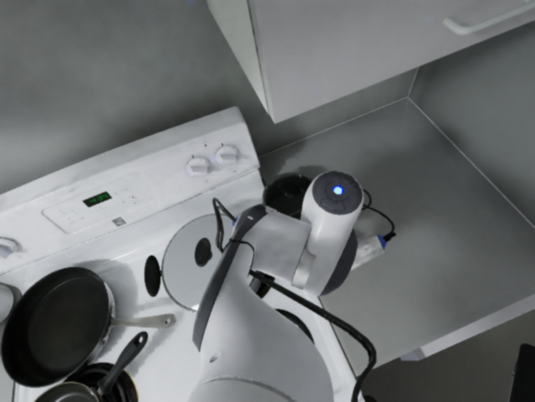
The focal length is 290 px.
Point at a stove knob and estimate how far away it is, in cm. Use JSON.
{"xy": [194, 167], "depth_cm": 65.9}
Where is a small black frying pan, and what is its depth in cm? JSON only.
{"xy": [72, 389], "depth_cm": 66.5}
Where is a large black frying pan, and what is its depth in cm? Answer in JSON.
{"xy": [71, 328], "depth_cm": 73.8}
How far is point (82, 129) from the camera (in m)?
0.630
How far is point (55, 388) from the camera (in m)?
0.652
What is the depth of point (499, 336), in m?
1.375
